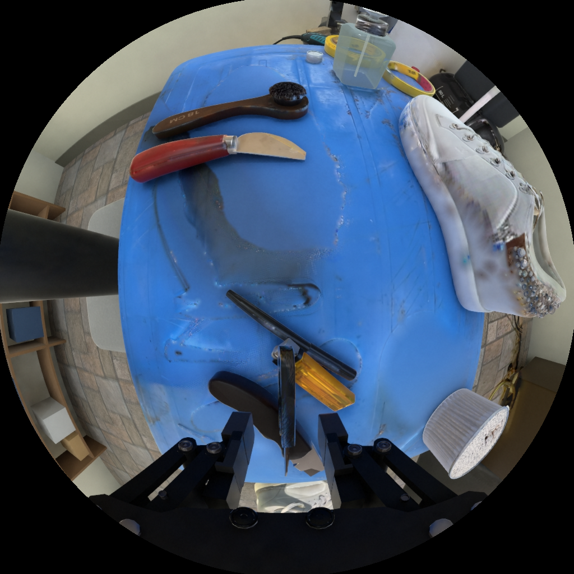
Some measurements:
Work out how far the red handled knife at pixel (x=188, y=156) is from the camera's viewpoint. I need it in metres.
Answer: 0.133 metres.
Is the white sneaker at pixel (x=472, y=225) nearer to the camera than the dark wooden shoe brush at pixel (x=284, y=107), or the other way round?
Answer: The white sneaker.
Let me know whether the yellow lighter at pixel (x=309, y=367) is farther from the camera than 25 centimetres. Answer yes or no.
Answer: No.
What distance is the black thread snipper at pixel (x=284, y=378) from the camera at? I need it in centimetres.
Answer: 11.8 centimetres.
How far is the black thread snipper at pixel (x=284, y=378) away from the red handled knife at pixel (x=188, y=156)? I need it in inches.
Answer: 7.5 inches.
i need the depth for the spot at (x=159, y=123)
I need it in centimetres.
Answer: 13.9 centimetres.
